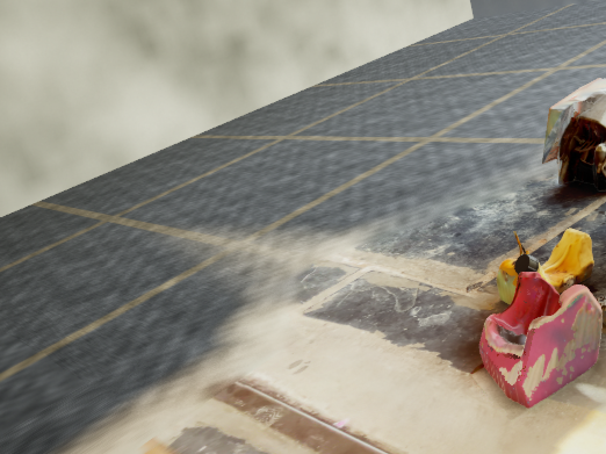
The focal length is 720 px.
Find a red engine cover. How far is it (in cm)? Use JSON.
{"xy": [568, 346], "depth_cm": 129.0}
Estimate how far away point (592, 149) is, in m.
2.020
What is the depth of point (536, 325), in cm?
126.4
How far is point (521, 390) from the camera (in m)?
1.249
